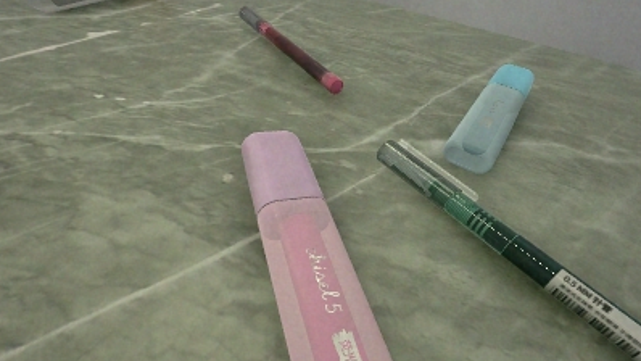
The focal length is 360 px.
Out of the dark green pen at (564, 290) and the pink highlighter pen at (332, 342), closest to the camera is the pink highlighter pen.
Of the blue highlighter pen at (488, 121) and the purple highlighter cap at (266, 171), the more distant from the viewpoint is the blue highlighter pen.
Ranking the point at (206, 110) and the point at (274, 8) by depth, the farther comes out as the point at (274, 8).
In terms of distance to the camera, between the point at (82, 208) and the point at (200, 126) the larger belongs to the point at (200, 126).
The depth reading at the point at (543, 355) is 4 in.
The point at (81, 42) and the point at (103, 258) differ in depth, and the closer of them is the point at (103, 258).
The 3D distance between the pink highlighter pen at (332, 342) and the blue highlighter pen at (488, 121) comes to 6 in.
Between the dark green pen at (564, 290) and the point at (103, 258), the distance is 6 in.
